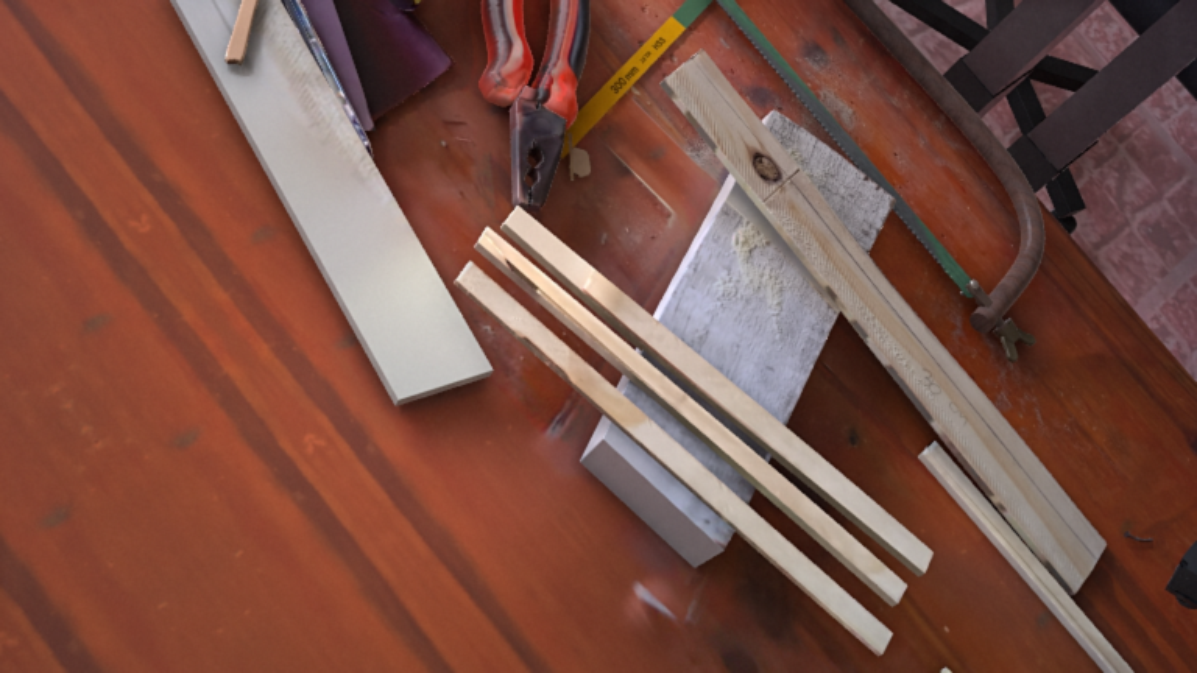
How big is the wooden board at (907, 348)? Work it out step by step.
Actual size ≈ 39.9 cm
Endpoints: (678, 67), (1090, 573)
Size in the image = √((1090 − 678)² + (573 − 67)²) = 653 px
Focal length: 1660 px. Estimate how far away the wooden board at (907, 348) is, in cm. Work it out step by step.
Depth = focal length × actual size / size in the image = 1660 × 39.9 / 653 = 101.4 cm
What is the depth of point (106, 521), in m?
0.781
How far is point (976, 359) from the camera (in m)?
1.069
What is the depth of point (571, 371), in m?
0.885
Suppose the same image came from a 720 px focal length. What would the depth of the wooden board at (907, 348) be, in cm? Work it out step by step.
Depth = focal length × actual size / size in the image = 720 × 39.9 / 653 = 44.0 cm
